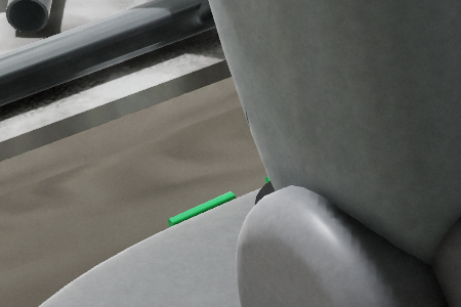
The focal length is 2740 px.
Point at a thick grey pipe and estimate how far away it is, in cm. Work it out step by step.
Position in the image: (163, 19)
Edge pixels: (54, 36), (70, 80)
Apparent size = √((70 - 54)² + (80 - 36)²) = 47 px
Physical size ≈ 2.8 cm
Distance from the camera = focal length · physical size / apparent size = 2740 · 2.8 / 47 = 163.2 cm
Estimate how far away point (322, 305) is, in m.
1.220
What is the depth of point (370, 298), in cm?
120.1
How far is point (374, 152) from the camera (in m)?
1.189
